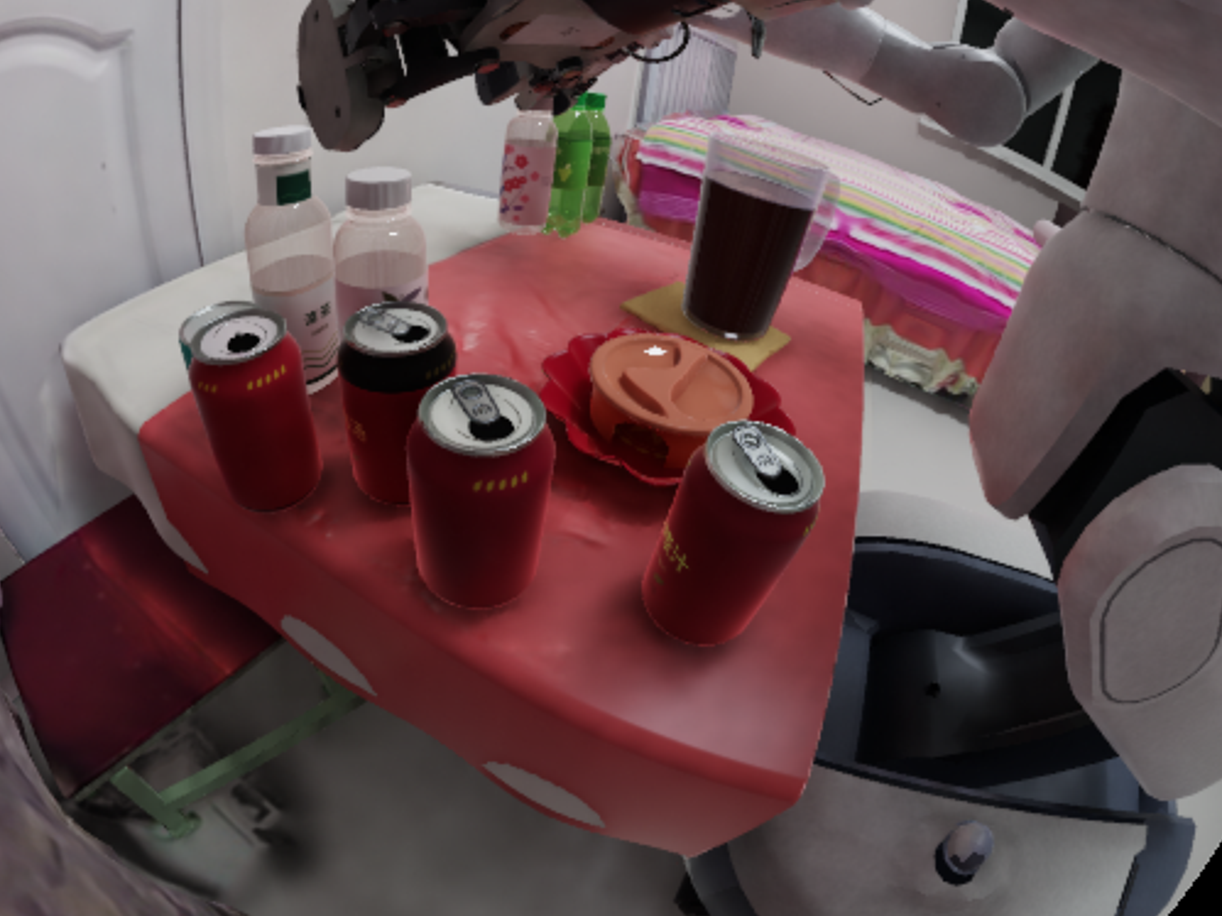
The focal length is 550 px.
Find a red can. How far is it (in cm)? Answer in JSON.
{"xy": [500, 442], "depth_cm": 22.3}
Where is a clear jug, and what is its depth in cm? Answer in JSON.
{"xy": [765, 194], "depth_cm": 43.4}
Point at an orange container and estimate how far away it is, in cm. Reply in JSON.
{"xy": [686, 393], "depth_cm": 40.9}
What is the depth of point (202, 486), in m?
0.332
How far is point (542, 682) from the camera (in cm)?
25.1
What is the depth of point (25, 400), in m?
0.441
